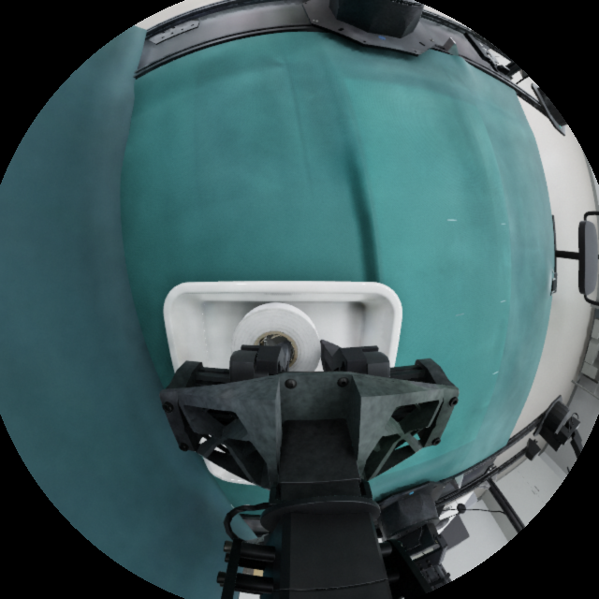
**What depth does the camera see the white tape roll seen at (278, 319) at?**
Approx. 174 millimetres.

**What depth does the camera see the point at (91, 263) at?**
Approx. 171 millimetres.

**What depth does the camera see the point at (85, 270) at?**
Approx. 163 millimetres.

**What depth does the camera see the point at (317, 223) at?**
Approx. 210 millimetres.

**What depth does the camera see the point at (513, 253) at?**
Approx. 220 millimetres.

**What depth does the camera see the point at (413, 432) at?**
Approx. 93 millimetres.

